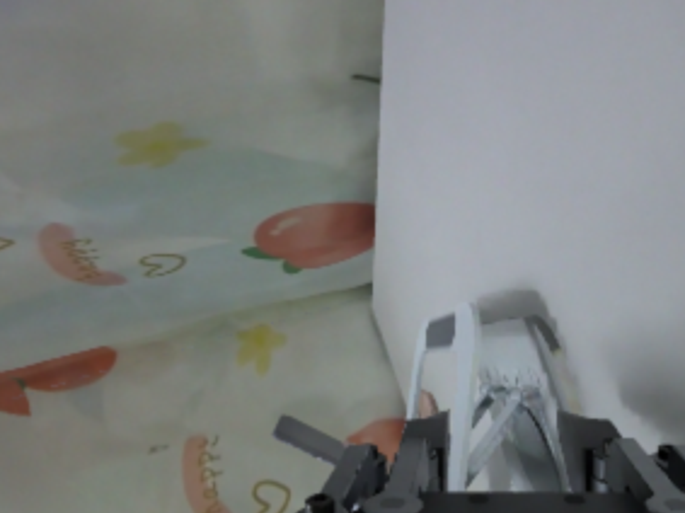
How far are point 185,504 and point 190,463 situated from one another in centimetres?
5.1

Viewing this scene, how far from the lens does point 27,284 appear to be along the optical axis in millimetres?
739

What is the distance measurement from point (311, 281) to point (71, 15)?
542mm

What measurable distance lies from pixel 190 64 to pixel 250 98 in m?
0.06

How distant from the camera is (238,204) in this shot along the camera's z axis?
2.296 ft

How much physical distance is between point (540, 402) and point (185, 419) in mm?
726

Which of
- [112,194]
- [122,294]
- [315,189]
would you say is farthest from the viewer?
[122,294]

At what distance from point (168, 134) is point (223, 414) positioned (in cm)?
48.8

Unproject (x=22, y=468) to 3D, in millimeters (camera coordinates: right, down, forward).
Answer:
(-415, 280, 919)

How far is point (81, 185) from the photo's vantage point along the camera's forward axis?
0.60 meters

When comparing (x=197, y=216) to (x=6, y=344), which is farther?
(x=6, y=344)

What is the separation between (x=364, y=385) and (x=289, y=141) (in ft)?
1.48

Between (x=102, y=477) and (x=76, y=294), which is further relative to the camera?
(x=102, y=477)

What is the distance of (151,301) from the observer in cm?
85.6

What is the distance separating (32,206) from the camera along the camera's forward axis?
616 mm

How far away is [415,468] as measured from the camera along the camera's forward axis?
13.4 cm

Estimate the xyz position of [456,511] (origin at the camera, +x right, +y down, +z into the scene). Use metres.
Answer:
(0.023, 0.051, 0.127)

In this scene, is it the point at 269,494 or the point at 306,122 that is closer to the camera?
the point at 306,122

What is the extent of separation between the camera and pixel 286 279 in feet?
2.86

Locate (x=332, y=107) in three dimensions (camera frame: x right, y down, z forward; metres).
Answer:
(-0.007, -0.130, 0.563)

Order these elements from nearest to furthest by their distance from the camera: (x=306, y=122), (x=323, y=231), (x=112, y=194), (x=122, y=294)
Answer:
(x=306, y=122), (x=112, y=194), (x=323, y=231), (x=122, y=294)

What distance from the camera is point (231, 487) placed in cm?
88.3

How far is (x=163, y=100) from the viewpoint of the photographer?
51.9 cm
